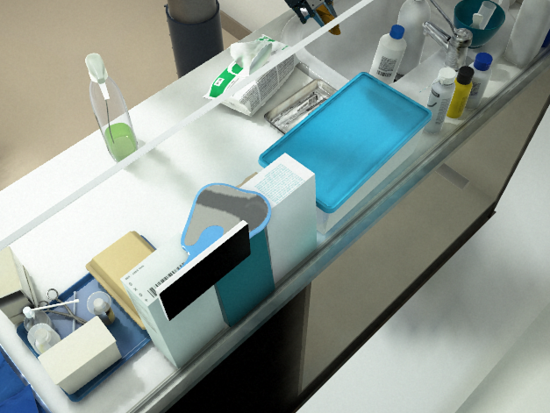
The distance from the camera to the clear spray bottle at (110, 117) is 1.21 m.
The distance from the camera to the white teal glove box at (282, 188) is 1.01 m.
The distance from the camera to the cream rectangular box at (75, 367) is 0.99 m.
The distance from the camera to the medium white bottle at (395, 53) is 1.53 m.
The distance from the camera to the blue box lid at (349, 132) is 1.22 m.
The distance from the camera to the spot at (262, 190) is 1.01 m.
